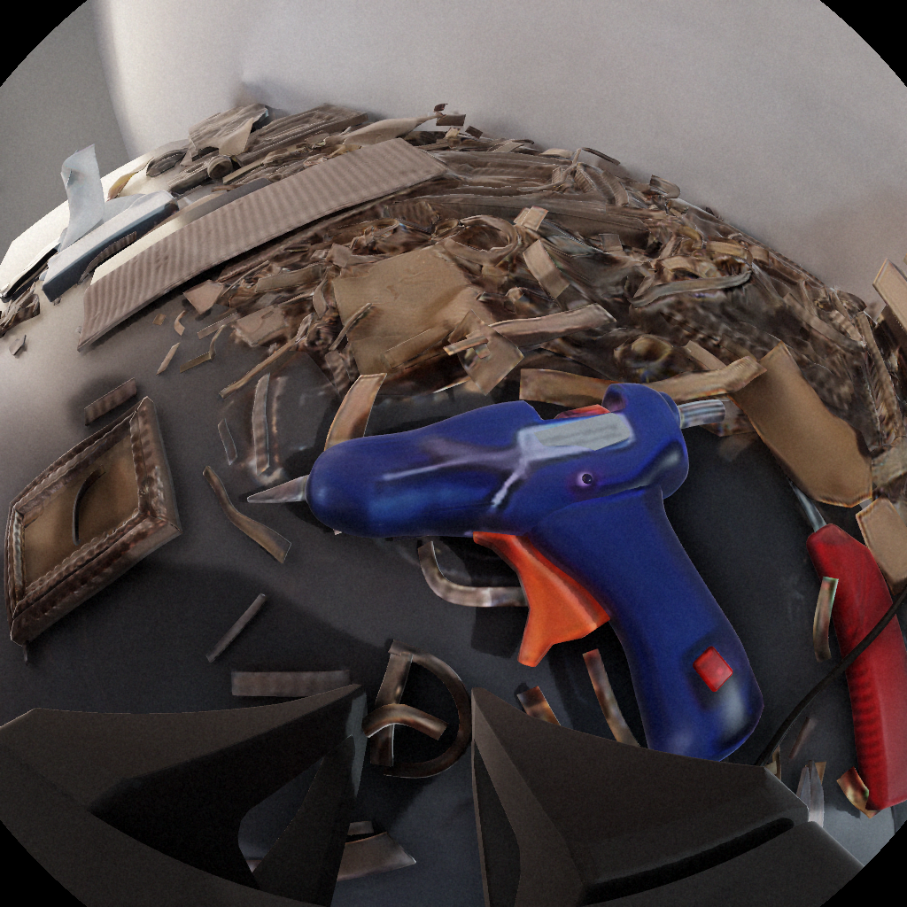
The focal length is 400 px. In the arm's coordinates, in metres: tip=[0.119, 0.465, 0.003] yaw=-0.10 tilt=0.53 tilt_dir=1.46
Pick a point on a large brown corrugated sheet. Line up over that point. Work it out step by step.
Large brown corrugated sheet: at (234, 227)
Going straight down, the gripper lands at: (419, 709)
Offset right in the image: about -0.128 m
Offset up in the image: about 0.232 m
Image right, in the arm's axes = (cos(yaw), sin(yaw)) = (cos(-0.10), sin(-0.10)) = (0.995, -0.100)
Image up, in the arm's axes = (-sin(yaw), cos(yaw)) = (0.100, 0.995)
Move = offset right * image right + offset up * image up = -0.128 * (0.995, -0.100) + 0.232 * (0.100, 0.995) = (-0.104, 0.244) m
Goal = tip + move = (0.119, 0.465) + (-0.104, 0.244) = (0.015, 0.709) m
Distance to move = sqrt((-0.104)^2 + 0.244^2) = 0.265 m
Already lined up (within 0.02 m)? 0.265 >= 0.02, so no
